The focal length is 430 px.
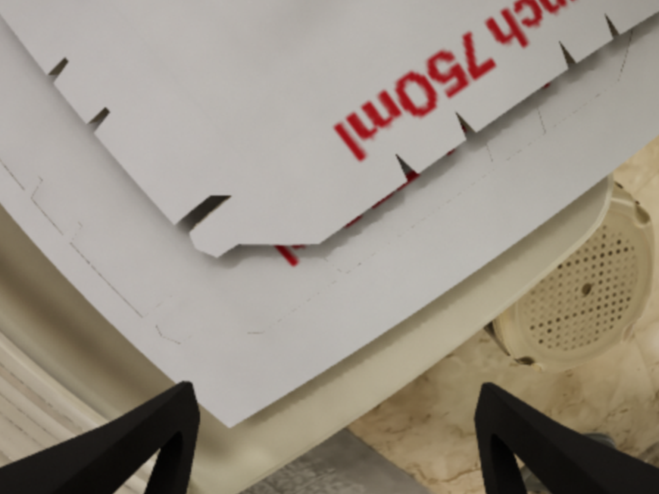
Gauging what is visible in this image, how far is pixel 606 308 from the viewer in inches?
22.57

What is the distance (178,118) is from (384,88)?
0.253ft

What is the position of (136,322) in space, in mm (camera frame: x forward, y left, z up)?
(194, 94, -36)

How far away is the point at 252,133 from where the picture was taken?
0.16 meters

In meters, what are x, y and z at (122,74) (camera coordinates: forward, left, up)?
(0.144, 0.078, 0.067)

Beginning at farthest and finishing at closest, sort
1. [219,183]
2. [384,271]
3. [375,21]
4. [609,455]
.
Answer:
[384,271] → [219,183] → [375,21] → [609,455]

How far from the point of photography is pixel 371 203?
0.17m

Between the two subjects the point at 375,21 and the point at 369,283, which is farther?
the point at 369,283

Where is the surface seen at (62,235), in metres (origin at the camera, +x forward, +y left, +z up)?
(0.176, 0.125, 0.007)

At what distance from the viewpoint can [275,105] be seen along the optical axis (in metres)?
0.15

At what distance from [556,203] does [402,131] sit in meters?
0.08

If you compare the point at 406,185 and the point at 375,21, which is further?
the point at 406,185

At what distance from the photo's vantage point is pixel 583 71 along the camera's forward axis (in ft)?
0.52

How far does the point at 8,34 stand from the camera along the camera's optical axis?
0.460ft

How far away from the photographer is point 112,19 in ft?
0.45

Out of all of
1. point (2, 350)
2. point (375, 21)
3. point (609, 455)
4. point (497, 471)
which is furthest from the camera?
point (2, 350)

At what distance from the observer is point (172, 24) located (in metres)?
0.14

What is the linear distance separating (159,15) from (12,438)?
234mm

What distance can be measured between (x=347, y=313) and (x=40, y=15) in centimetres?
19.0

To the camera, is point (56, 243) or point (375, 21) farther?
point (56, 243)

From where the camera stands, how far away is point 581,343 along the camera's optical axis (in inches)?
23.34

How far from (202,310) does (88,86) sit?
11.2cm

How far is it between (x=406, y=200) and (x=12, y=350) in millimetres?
261
